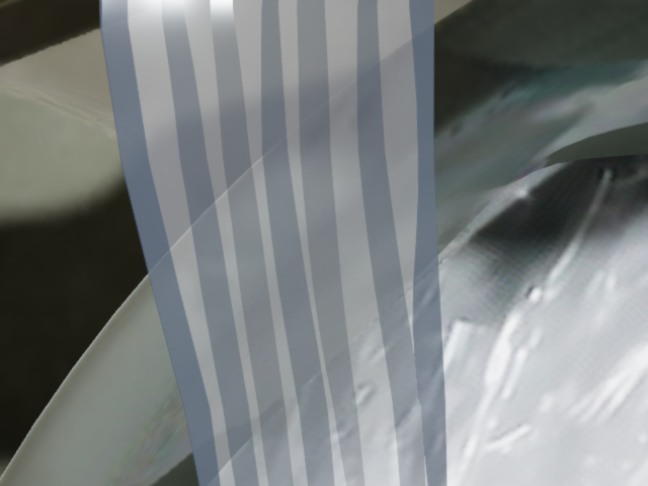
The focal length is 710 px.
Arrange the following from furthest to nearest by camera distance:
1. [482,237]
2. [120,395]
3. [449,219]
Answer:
[449,219], [482,237], [120,395]

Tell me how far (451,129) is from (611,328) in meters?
0.08

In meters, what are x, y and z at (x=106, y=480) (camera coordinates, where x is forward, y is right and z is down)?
(0.144, -0.044, 0.048)

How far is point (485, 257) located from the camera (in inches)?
7.52

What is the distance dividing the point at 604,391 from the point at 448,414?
0.04 m

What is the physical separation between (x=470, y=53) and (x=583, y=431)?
0.11 m

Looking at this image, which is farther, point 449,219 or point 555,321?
point 449,219

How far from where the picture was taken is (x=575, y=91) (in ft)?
0.57

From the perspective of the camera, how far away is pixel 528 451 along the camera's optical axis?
19.6cm

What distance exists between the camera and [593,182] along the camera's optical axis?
190 millimetres

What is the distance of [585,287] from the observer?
0.634 ft

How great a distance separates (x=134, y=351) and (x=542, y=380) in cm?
11.3

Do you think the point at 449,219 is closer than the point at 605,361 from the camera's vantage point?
No

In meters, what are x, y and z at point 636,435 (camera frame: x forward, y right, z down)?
(0.193, 0.085, 0.053)

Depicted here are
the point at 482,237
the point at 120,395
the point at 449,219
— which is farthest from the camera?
the point at 449,219

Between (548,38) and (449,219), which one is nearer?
(548,38)

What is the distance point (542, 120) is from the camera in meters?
0.18

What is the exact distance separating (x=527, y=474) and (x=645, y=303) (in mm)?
57

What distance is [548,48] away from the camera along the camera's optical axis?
150 mm

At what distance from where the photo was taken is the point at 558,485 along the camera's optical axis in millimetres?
195

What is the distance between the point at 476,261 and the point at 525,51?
6.2 cm

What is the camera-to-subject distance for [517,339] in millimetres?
194

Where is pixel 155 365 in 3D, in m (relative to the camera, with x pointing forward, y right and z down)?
(0.143, -0.034, 0.025)
